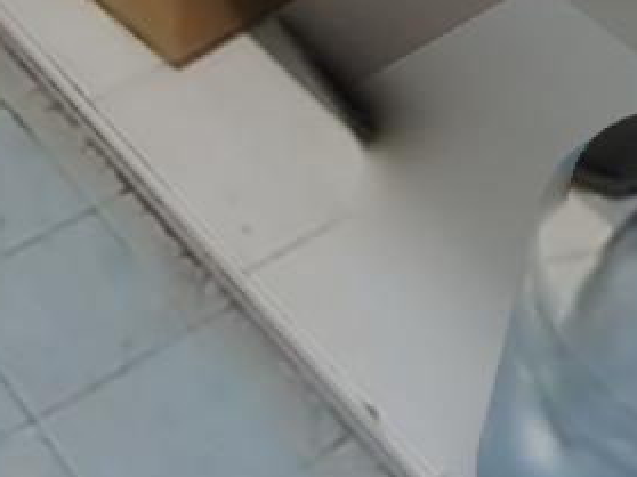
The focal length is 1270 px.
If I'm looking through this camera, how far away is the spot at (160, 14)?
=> 144.6 cm
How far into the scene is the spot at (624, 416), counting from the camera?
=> 91.2 cm
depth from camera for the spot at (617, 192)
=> 91.5 cm
